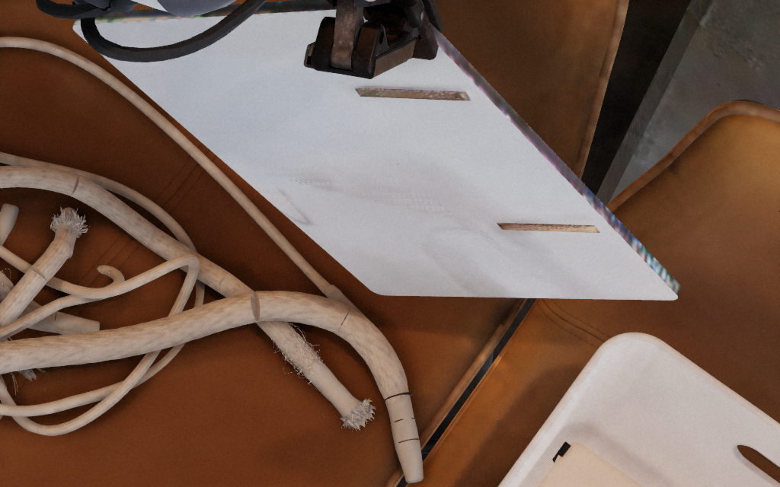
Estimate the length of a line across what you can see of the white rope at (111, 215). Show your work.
True size: about 15.1 cm
Edge pixels: (8, 165), (233, 275)
Apparent size = sqrt((233 - 8)^2 + (275 - 165)^2) = 250 px
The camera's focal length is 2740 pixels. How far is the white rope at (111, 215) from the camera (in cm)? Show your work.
Distance from the camera = focal length * true size / apparent size = 2740 * 15.1 / 250 = 165.5 cm
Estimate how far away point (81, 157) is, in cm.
170.1
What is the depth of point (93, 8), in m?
1.024
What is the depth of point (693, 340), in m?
1.612
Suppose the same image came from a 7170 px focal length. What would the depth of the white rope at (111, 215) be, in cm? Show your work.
Distance from the camera = focal length * true size / apparent size = 7170 * 15.1 / 250 = 433.1 cm
